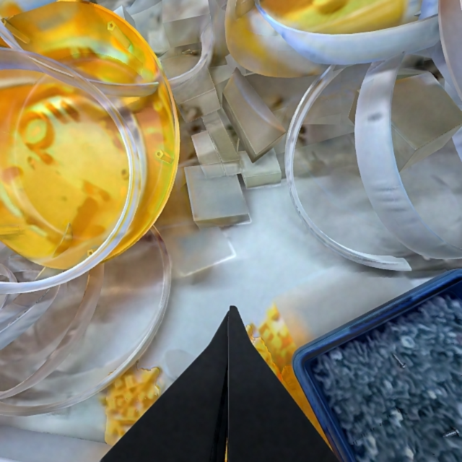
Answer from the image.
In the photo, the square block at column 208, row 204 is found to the left of the gripper.
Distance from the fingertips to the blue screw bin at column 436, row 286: 0.122 metres.
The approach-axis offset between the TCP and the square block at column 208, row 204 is 0.132 metres.
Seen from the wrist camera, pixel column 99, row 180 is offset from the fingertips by 0.126 metres to the left.
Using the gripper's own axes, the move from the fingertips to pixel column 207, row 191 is 0.033 metres to the left, 0.034 metres up and 0.144 metres forward.
